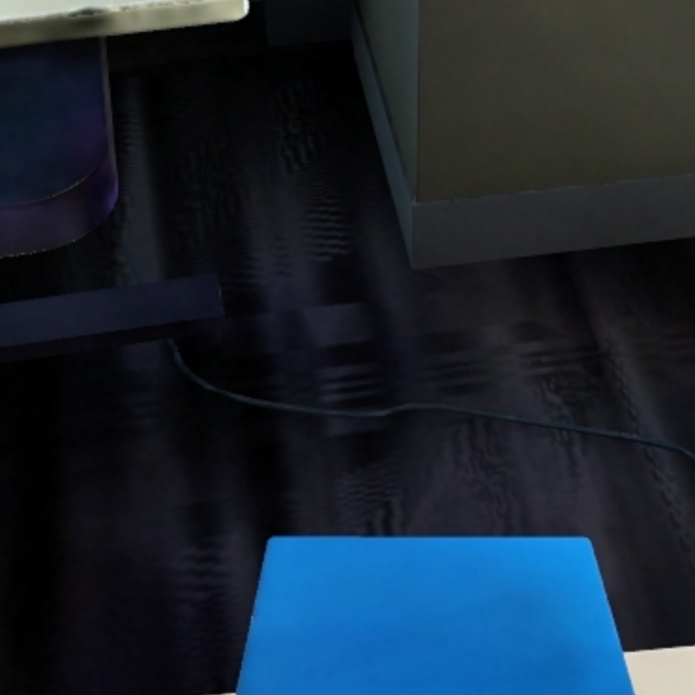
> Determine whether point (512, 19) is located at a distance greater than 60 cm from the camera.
Yes
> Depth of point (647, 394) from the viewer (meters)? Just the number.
1.501
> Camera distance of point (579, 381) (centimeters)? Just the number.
152.0
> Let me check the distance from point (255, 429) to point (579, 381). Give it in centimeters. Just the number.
38.0
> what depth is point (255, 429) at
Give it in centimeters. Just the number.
148.5
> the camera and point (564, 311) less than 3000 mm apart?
Yes
